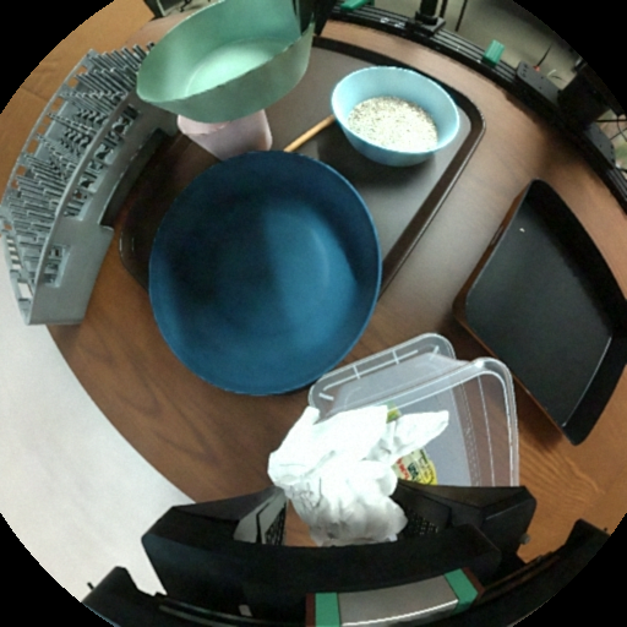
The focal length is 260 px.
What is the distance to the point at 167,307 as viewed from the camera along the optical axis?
214 mm

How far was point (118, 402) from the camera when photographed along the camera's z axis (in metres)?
0.281

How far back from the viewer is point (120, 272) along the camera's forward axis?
0.888 ft

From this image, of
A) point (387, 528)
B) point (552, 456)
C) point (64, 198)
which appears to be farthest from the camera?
point (552, 456)

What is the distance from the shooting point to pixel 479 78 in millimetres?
193

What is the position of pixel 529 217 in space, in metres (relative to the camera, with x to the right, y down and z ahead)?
(0.240, -0.107, 0.198)

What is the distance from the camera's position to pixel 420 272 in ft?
0.728

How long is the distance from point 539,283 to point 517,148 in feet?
0.556

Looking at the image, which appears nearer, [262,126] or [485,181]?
[262,126]

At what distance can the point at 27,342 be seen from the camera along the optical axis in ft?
0.815

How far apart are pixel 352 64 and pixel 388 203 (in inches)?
8.57

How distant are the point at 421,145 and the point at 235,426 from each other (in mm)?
352

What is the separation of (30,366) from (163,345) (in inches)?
11.65

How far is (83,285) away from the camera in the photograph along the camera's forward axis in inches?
10.31

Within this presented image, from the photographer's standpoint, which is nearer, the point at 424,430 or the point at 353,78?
the point at 424,430

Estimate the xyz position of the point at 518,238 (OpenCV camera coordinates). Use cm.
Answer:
(21.8, -8.0, 20.2)

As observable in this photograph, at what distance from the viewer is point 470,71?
19.4 cm
